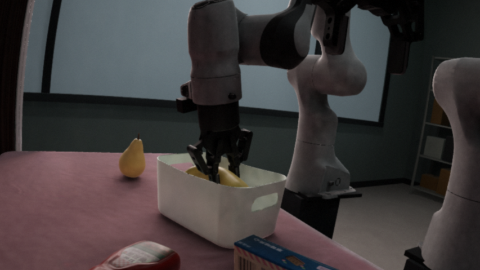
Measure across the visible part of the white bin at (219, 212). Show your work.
True size ≈ 23.5 cm
Opposite edges: (157, 188), (278, 215)
Size in the image = √((278 − 157)² + (215 − 188)²) = 124 px
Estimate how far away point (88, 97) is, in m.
2.099
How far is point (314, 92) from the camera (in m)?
0.918
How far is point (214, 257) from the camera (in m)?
0.504
